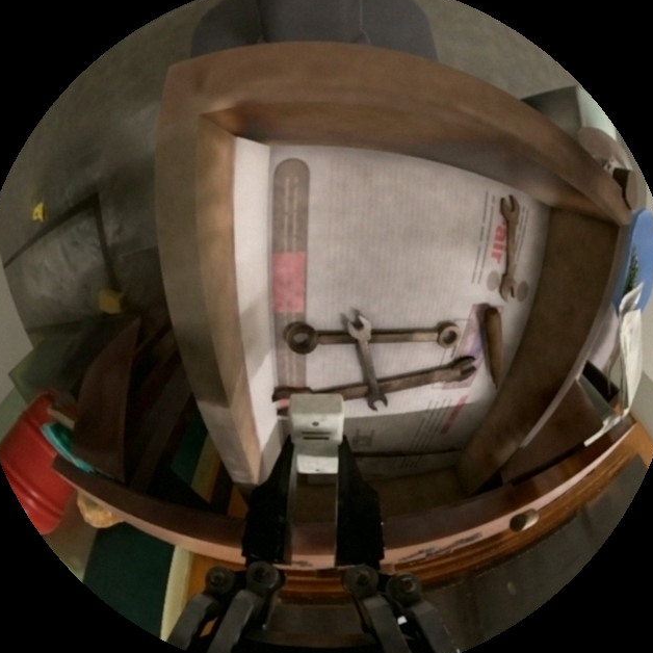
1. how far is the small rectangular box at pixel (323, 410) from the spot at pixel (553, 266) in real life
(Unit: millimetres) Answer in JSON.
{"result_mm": 208}
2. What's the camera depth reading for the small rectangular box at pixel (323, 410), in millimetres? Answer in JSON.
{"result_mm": 89}
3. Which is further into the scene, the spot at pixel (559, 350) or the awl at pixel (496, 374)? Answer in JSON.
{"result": "awl at pixel (496, 374)"}
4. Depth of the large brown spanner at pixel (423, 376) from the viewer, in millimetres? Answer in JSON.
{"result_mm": 188}
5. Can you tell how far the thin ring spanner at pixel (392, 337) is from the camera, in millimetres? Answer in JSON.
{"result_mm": 170}
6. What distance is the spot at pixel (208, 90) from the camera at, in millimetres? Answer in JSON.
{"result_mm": 47}
